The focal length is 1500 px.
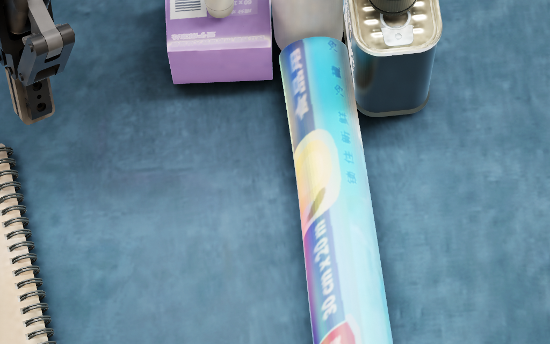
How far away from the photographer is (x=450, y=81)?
0.99 m

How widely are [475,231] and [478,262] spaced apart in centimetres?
2.0

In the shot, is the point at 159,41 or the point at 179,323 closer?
the point at 179,323

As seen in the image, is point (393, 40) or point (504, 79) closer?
point (393, 40)

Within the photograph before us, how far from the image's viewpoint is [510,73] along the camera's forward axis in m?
0.99

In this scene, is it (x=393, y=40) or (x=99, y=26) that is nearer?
(x=393, y=40)

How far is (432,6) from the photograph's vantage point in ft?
3.00

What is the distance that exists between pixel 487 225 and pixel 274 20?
0.626 ft

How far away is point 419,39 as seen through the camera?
2.974 ft

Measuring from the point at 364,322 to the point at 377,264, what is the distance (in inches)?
1.69

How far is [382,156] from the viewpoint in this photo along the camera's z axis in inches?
38.28

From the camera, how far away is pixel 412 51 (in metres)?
0.90

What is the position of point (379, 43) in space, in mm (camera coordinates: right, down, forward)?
(63, -78, 906)

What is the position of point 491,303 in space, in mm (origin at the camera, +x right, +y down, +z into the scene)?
(134, 82, 930)

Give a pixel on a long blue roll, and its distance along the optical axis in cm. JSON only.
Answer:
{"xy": [346, 262], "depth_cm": 89.9}

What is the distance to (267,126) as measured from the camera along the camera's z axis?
38.71 inches

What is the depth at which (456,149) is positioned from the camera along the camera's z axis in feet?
3.19

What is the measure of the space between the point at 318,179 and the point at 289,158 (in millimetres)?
56
